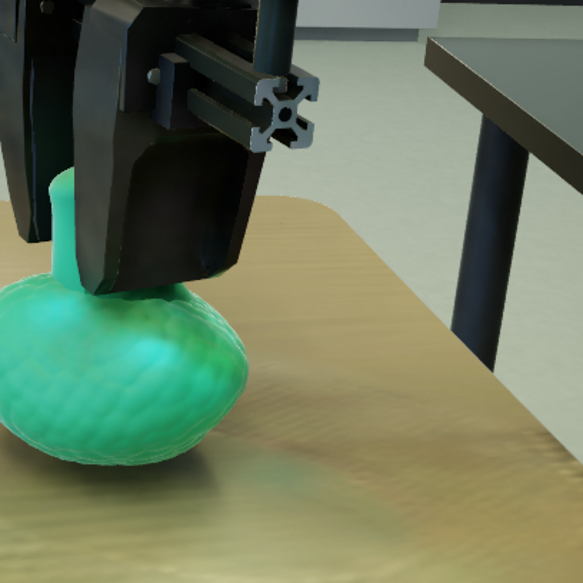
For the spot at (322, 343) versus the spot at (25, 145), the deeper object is the spot at (322, 343).
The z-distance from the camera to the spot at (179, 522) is 27.2 centimetres.
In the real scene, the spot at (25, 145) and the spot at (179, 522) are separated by 6.8 centimetres, point to point.
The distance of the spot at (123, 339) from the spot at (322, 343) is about 9.2 centimetres.
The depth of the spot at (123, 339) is 26.1 centimetres.
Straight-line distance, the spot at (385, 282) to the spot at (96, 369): 13.5 centimetres.
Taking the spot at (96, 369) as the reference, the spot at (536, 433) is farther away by 5.6 centimetres.
